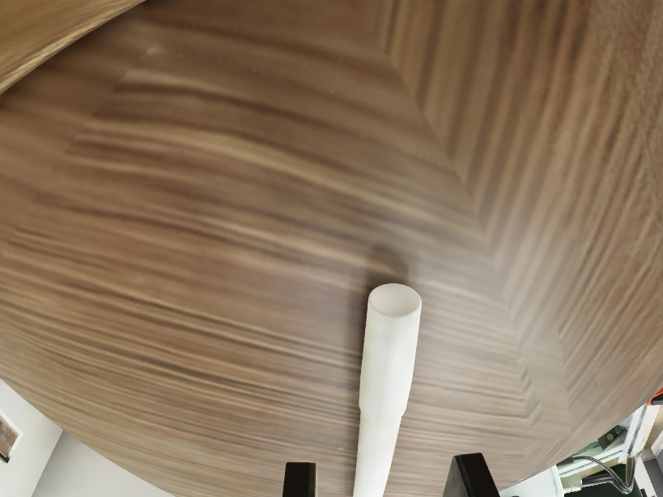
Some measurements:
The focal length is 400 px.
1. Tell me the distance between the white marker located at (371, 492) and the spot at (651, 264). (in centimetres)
14.2 centimetres
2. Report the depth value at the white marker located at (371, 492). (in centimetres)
15.0 centimetres
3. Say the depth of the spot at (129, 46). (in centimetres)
7.4 centimetres
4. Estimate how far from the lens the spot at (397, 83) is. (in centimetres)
7.9 centimetres
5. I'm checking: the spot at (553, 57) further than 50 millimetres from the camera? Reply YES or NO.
YES
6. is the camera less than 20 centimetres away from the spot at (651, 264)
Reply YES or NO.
YES
